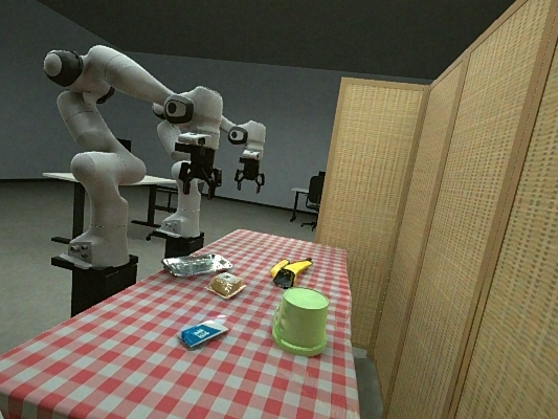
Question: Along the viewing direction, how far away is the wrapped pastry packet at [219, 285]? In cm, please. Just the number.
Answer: 92.0

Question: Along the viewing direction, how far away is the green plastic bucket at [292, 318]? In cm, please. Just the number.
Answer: 68.0

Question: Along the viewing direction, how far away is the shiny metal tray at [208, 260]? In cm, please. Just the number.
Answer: 121.3

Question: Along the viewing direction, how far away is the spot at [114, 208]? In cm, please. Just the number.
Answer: 95.7

